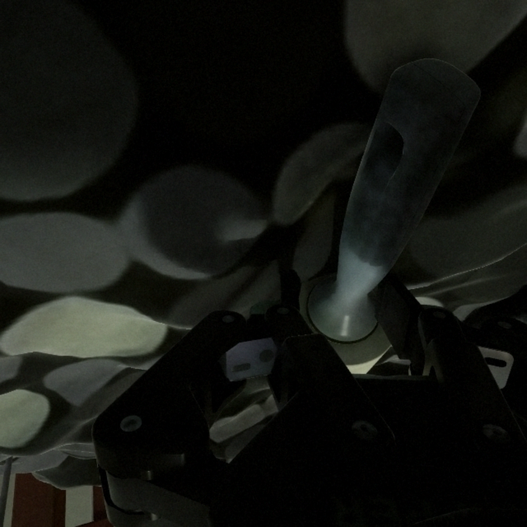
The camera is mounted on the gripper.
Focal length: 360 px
<question>How far does the spot at pixel [488, 245] sit from the gripper fingertips?</question>
<answer>8.8 centimeters</answer>
<question>How far does the spot at pixel [226, 443] sit from the gripper fingertips?</question>
<answer>38.5 centimeters</answer>
<question>How far does the spot at pixel [143, 329] sit from the gripper fingertips?</question>
<answer>11.0 centimeters</answer>
